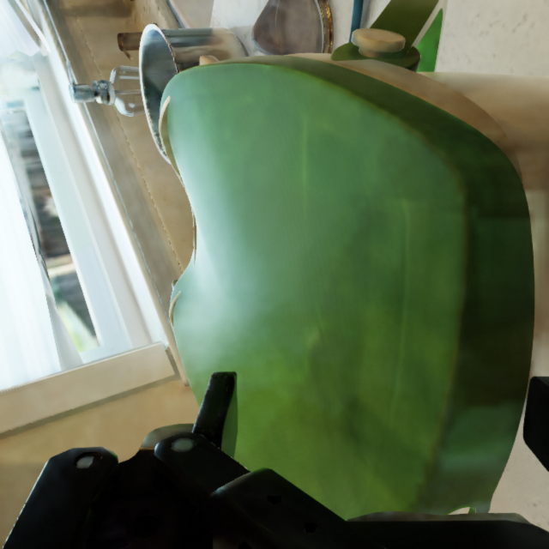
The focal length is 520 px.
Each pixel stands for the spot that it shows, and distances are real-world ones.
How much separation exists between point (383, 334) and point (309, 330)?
0.039 meters

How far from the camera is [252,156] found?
197 mm

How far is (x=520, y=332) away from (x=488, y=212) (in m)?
0.037

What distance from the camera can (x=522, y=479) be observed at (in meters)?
0.431

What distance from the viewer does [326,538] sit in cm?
7.9

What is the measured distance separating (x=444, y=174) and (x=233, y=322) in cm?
15.1

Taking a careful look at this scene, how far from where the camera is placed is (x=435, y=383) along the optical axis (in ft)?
0.484

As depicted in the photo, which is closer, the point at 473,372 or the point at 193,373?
the point at 473,372

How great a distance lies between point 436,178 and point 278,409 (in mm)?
142

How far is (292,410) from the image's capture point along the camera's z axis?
223 mm

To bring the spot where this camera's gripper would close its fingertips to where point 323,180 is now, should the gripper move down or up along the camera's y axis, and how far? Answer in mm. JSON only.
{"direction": "up", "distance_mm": 64}

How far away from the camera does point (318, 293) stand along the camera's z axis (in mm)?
182

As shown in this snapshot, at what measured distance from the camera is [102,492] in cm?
9.8

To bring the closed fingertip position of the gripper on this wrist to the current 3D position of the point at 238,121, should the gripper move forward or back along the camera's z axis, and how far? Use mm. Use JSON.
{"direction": "forward", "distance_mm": 29}

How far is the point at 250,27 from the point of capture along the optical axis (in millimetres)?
643

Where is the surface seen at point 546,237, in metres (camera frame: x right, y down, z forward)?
(0.091, -0.012, 0.175)

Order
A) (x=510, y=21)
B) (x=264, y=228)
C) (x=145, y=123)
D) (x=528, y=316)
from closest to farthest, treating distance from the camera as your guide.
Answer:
1. (x=528, y=316)
2. (x=264, y=228)
3. (x=510, y=21)
4. (x=145, y=123)

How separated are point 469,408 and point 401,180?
67 millimetres

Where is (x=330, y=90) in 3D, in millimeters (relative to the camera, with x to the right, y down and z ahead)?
(16, -53, 151)

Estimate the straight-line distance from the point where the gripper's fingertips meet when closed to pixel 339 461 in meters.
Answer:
0.048

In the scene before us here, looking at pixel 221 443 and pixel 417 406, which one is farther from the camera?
pixel 417 406

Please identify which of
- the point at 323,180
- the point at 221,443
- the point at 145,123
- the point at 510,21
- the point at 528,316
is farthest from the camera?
the point at 145,123

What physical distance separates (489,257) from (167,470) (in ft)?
0.296

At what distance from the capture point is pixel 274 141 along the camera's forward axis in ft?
0.594

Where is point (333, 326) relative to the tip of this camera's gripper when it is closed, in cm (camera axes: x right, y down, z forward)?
(-1.2, -1.7, 0.9)

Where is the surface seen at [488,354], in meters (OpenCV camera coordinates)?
(0.058, 0.022, 0.142)
